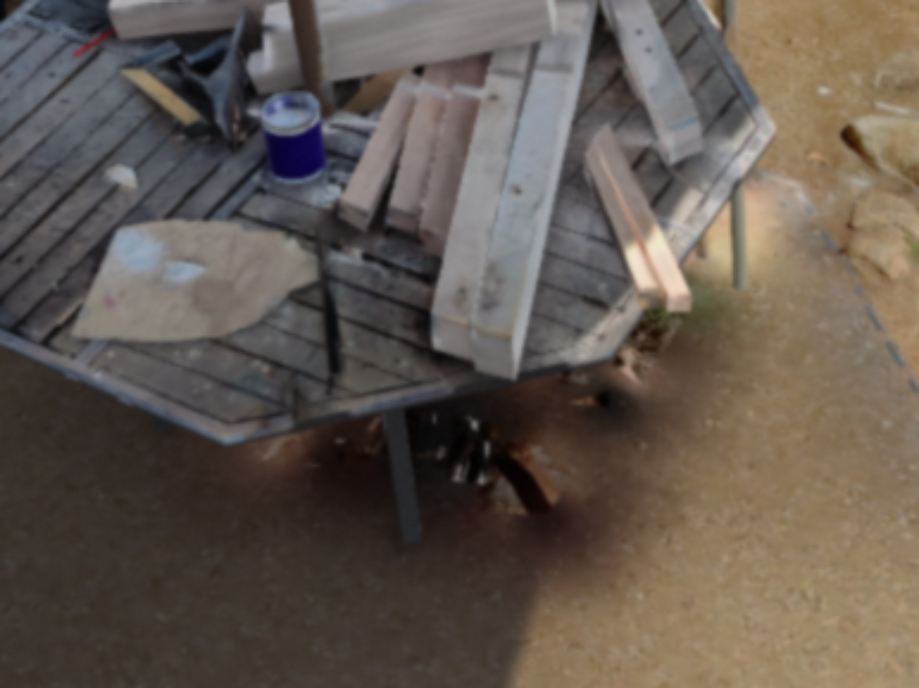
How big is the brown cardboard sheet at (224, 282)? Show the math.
Physical size ≈ 40.4 cm
Edge pixels: (93, 282), (318, 282)
Size in the image = 318 − 93 = 225 px
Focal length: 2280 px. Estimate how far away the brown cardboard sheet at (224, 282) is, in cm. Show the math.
Distance from the camera = focal length × physical size ÷ size in the image = 2280 × 40.4 ÷ 225 = 409.4 cm
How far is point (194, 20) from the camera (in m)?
4.53
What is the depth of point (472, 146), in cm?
404.3
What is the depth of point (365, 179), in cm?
406.4
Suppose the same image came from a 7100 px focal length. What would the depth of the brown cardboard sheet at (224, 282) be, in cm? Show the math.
Distance from the camera = focal length × physical size ÷ size in the image = 7100 × 40.4 ÷ 225 = 1274.8 cm
